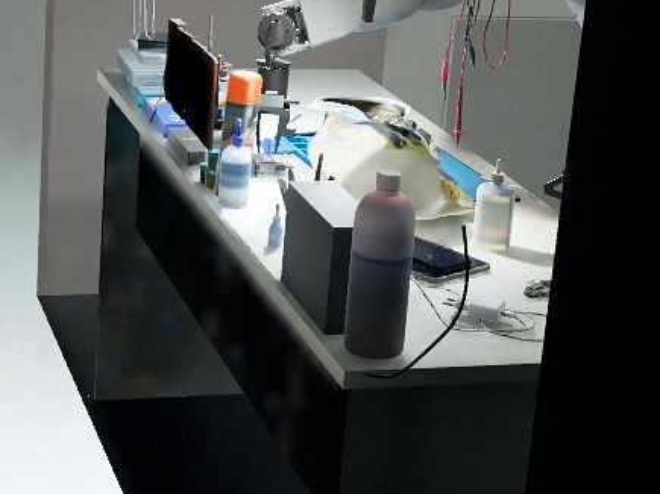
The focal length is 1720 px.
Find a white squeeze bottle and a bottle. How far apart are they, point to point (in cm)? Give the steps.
White squeeze bottle: at (498, 235), depth ≈ 266.4 cm
Bottle: at (231, 158), depth ≈ 276.6 cm
Difference across the image ≈ 43.1 cm
Depth difference = 276.6 − 266.4 = 10.2 cm
Straight-line distance = √(difference across the image² + depth difference²) = √(43.1² + 10.2²) = 44.3 cm
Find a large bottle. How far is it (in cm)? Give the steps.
Position in the image: (389, 226)
Edges: (372, 358), (387, 189)
Apparent size = √((387 − 372)² + (358 − 189)²) = 170 px
True size ≈ 21.9 cm
Distance = focal length × true size ÷ apparent size = 1720 × 21.9 ÷ 170 = 221.6 cm
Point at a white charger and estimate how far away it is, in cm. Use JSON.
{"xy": [495, 314], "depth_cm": 234.8}
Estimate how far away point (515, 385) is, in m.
2.274
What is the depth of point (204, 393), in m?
3.969
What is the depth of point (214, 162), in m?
2.875
